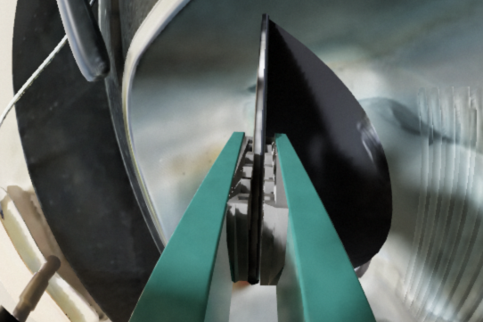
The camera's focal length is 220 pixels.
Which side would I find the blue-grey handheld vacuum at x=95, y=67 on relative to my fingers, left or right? Compared with the jaws, the blue-grey handheld vacuum at x=95, y=67 is off to the left.
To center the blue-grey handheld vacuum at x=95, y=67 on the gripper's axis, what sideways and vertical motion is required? The sideways and vertical offset from the gripper's axis to the blue-grey handheld vacuum at x=95, y=67 is 155 mm to the left and 55 mm up.
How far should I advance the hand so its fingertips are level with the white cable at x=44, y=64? The axial distance from the jaws to the white cable at x=44, y=64 is 93 mm.
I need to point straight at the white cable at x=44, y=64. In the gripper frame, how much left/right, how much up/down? Aligning the claw with the white cable at x=44, y=64 in the tool frame takes 229 mm to the left and 77 mm up.
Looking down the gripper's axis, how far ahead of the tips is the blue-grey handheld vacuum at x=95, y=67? The along-axis distance from the fingertips to the blue-grey handheld vacuum at x=95, y=67 works out to 103 mm.
